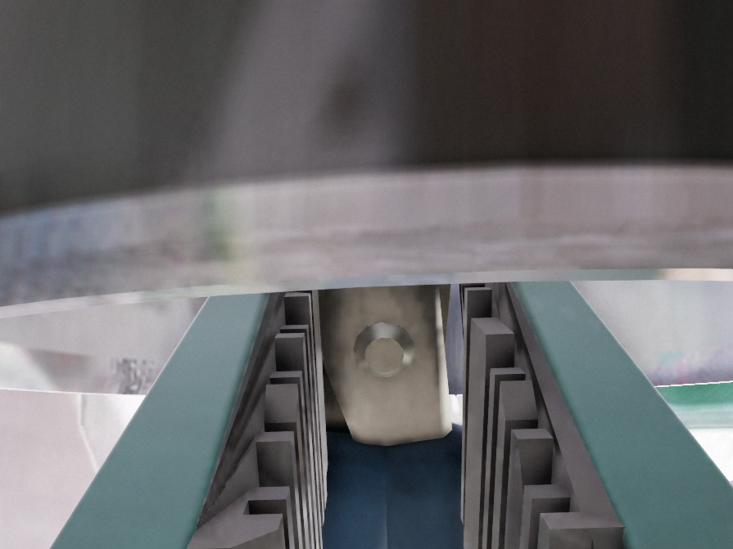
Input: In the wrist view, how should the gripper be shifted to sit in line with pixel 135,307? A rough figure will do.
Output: left: 1 inch and up: 0 inches
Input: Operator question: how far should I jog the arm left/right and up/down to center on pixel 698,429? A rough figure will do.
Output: right: 6 inches and down: 6 inches
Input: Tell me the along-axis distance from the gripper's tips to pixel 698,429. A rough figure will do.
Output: 10 inches
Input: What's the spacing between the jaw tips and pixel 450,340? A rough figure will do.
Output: 1 inch
